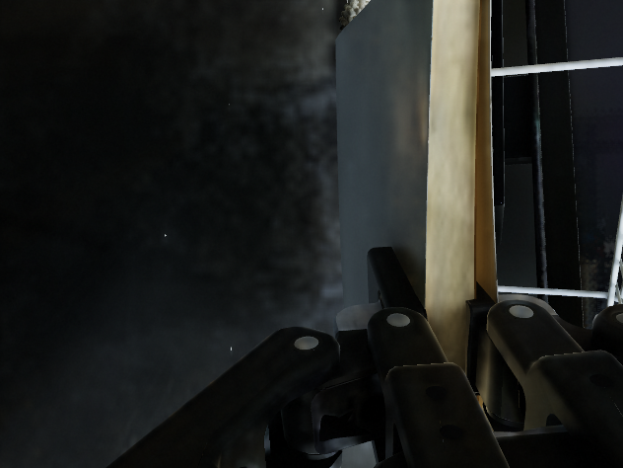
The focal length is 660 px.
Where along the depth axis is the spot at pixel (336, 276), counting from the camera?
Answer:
About 36.8 cm
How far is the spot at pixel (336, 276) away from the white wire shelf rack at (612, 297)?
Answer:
About 32.6 cm
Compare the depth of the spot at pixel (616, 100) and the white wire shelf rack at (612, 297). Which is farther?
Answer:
The spot at pixel (616, 100)
